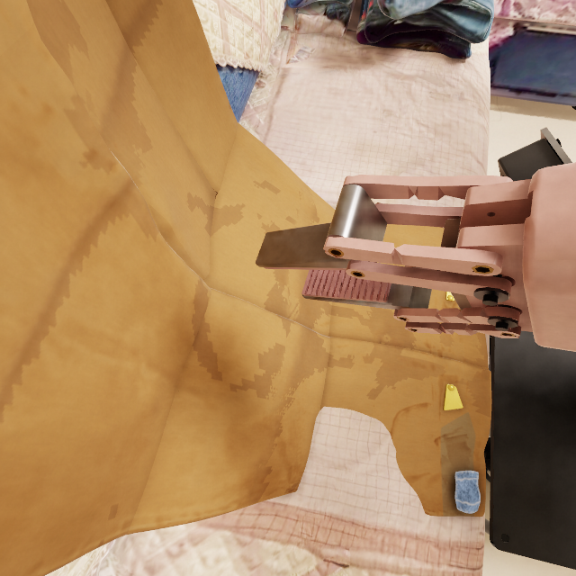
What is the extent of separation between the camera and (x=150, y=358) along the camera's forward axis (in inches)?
10.27

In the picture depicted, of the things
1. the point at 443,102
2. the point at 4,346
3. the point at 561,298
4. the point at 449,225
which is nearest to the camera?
the point at 561,298

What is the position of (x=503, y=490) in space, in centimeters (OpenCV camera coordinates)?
(36.5, 34.2, 55.5)

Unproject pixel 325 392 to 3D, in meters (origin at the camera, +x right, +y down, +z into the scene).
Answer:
(0.056, 0.158, 0.493)

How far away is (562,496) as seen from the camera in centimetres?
55.0

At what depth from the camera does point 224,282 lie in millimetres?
382

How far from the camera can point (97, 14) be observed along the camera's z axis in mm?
205

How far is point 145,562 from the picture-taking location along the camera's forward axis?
432mm

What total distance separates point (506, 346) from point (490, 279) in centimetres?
64.3

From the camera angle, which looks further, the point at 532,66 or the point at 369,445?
the point at 532,66

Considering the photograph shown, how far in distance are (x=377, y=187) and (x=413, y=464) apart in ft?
1.541

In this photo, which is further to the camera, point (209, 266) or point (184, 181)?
point (209, 266)

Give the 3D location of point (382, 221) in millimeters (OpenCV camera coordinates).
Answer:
(39, -28, 137)

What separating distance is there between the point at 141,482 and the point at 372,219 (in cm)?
28.9

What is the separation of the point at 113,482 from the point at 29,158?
8.65 inches

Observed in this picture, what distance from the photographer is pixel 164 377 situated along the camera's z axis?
0.287 meters

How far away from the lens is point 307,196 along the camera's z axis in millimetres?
517

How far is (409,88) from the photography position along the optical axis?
2.324 feet

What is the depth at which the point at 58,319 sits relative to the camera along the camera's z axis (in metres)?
0.170

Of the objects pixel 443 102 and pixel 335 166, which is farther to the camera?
pixel 443 102

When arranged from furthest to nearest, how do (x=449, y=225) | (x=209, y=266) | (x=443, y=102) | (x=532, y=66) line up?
1. (x=532, y=66)
2. (x=443, y=102)
3. (x=209, y=266)
4. (x=449, y=225)

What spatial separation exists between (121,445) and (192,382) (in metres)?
0.094

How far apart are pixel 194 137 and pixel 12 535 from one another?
334 mm
